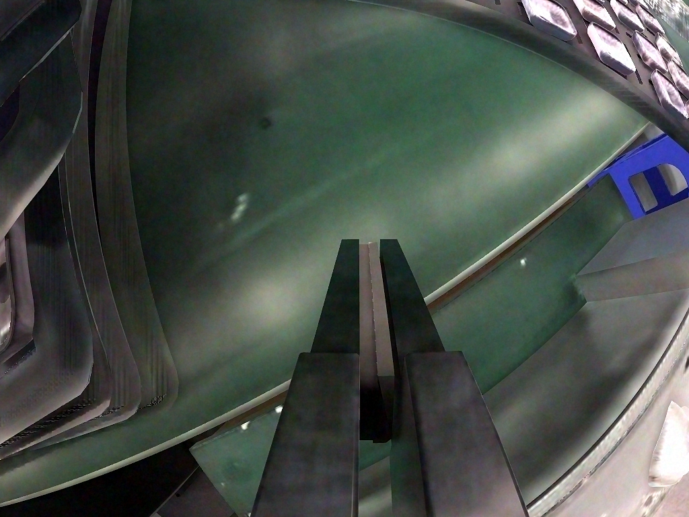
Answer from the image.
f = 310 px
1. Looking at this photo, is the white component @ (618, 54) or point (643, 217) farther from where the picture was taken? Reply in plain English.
Comparing how far the white component @ (618, 54) and point (643, 217) are from the camera, the farther is point (643, 217).
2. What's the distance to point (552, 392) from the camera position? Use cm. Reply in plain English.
From the lens, point (552, 392) is about 14.9 centimetres away.
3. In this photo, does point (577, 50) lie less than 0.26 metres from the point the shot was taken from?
Yes.
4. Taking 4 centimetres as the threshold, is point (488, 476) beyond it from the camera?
No.
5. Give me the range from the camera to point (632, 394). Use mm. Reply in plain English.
The depth of point (632, 394) is 95 millimetres.
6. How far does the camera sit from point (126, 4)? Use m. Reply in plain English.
Measured from the camera, point (126, 4) is 0.143 metres away.
